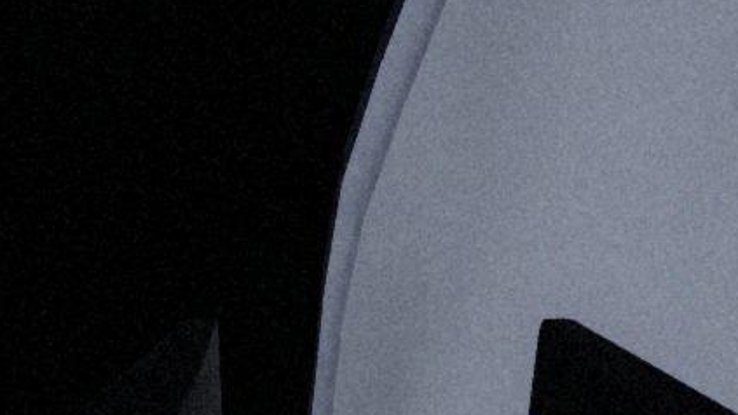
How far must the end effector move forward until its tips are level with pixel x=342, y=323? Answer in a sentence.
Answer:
In the pointing direction, the distance still to close between the jaws and pixel x=342, y=323 is 2.7 centimetres.
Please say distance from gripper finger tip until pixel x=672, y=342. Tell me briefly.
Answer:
Distance from the fingertips to pixel x=672, y=342: 4.8 centimetres.
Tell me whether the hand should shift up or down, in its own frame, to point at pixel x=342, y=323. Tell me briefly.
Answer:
You'd move down.
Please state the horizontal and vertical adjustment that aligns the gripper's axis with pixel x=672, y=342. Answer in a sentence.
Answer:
Move the gripper 3.7 centimetres to the right and 1.5 centimetres down.
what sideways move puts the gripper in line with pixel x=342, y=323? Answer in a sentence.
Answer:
The off-center distance of pixel x=342, y=323 from the gripper centerline is 0.2 centimetres to the left.
